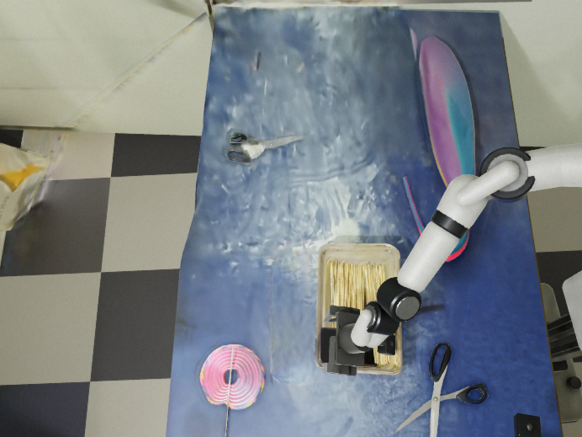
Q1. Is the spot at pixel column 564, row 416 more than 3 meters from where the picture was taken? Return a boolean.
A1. false

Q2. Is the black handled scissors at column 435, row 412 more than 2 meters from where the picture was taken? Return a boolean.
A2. false

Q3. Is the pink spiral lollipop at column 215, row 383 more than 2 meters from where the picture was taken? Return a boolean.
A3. false

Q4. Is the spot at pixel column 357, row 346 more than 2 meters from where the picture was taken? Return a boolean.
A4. false

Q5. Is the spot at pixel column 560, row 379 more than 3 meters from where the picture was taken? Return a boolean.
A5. false

